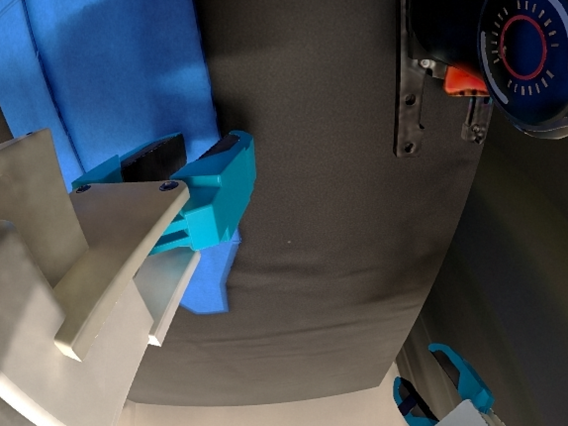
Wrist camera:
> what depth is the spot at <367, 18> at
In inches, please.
Approximately 6 inches.
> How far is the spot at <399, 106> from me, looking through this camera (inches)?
Approximately 8 inches.
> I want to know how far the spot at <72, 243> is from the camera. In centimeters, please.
Approximately 6 centimeters.
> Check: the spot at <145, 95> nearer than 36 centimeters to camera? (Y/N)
Y.
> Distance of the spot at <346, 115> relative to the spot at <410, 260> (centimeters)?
Approximately 23 centimeters.
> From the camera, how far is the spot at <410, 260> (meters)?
Approximately 0.35 meters.
